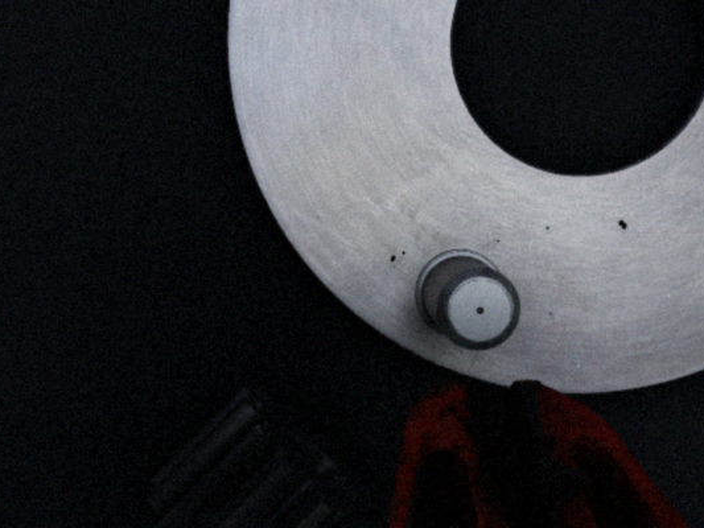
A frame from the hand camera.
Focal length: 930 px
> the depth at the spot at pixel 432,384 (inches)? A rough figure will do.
Approximately 8 in.
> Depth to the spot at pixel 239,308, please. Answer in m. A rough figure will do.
Looks like 0.19 m.
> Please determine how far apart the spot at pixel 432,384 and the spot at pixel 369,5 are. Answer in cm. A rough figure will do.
approx 8 cm
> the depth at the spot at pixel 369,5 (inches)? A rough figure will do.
Approximately 7 in.
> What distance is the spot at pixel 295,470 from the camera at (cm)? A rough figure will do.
15 cm or so.
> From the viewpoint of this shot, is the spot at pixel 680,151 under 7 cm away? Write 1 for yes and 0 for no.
0
